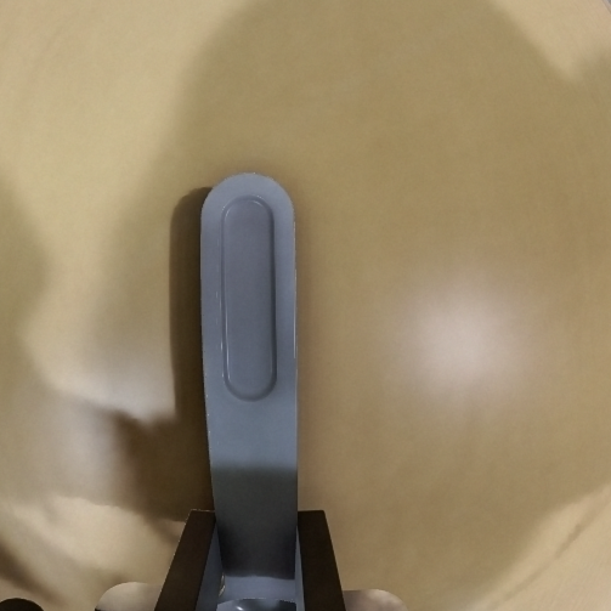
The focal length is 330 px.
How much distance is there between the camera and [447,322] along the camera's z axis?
0.09m

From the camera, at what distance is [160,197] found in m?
0.08

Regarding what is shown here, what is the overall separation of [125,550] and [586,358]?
186 mm

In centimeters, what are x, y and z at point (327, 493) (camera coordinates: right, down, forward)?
(0.8, 5.6, 9.0)

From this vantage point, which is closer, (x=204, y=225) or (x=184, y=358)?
(x=204, y=225)

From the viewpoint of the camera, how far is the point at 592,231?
97 mm

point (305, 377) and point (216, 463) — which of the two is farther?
point (305, 377)

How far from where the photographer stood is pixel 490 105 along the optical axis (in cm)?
9.0

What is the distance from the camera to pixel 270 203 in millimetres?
65

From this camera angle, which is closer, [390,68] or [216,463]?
[216,463]

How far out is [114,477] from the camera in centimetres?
8.3

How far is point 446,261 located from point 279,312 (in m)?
0.05

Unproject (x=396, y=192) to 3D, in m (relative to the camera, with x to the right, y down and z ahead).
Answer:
(0.026, -0.031, 0.088)

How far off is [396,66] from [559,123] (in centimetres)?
7.4

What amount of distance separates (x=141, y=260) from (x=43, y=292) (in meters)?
0.04

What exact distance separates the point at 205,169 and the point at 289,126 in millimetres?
26

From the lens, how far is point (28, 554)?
80mm

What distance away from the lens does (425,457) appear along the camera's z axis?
3.63 inches

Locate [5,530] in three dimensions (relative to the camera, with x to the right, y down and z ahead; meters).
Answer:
(-0.127, 0.100, 0.078)

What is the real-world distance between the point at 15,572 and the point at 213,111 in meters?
0.22

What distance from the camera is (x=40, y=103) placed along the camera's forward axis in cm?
7.5
